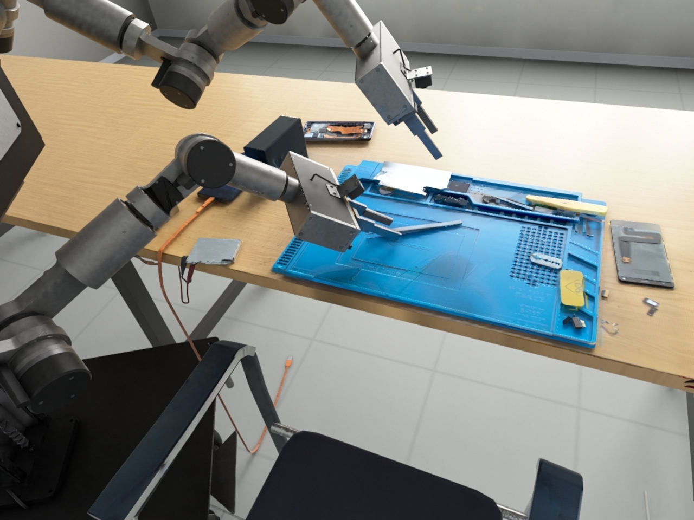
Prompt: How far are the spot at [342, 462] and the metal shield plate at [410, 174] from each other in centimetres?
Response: 50.8

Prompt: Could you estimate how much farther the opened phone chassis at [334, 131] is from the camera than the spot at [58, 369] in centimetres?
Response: 54.8

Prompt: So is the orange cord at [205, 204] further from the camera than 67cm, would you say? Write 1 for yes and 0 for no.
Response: 1

